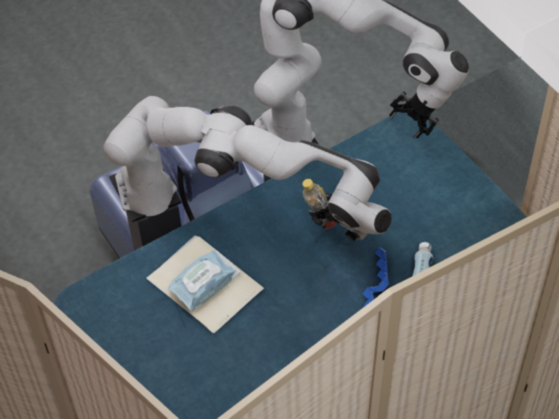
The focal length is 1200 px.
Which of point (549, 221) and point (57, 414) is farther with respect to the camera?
point (57, 414)

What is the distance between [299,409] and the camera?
2.541 meters

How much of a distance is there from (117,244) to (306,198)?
40.68 inches

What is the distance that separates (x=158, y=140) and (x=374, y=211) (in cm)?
65.4

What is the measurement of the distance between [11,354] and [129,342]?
0.734 meters

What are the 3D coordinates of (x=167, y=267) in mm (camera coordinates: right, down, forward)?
(-343, 178, 3700)

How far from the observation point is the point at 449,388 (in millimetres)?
3027

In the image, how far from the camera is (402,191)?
3.864 m

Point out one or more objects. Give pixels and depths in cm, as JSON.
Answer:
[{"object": "blue snake puzzle", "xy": [382, 260], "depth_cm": 366.7}]

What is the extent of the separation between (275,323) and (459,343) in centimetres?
84.4

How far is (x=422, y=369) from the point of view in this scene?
2851 millimetres

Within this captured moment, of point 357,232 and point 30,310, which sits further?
point 357,232

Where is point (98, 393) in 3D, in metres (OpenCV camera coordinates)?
(-0.393, 0.400, 2.619)

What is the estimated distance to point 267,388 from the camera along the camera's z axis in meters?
2.342

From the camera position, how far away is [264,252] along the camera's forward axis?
3.732 m

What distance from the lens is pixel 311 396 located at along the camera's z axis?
254.2 cm

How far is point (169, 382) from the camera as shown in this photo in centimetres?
346.4

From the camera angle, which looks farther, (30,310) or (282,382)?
(30,310)
